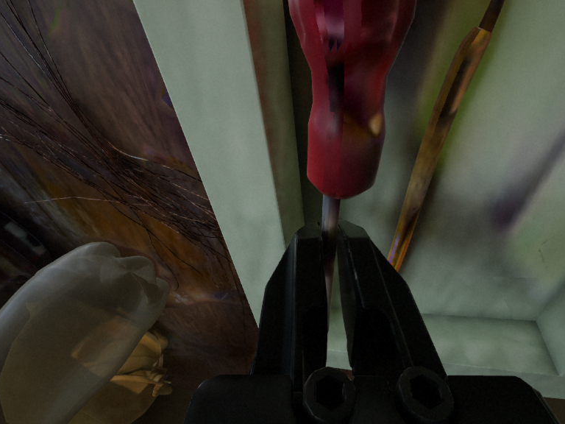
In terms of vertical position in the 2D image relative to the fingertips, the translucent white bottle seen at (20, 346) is further down.
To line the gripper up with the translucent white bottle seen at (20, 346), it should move 22.5 cm left and 13.0 cm down.
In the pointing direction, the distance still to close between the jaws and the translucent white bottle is 3.5 cm.
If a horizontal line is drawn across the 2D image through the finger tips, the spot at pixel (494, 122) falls above it.
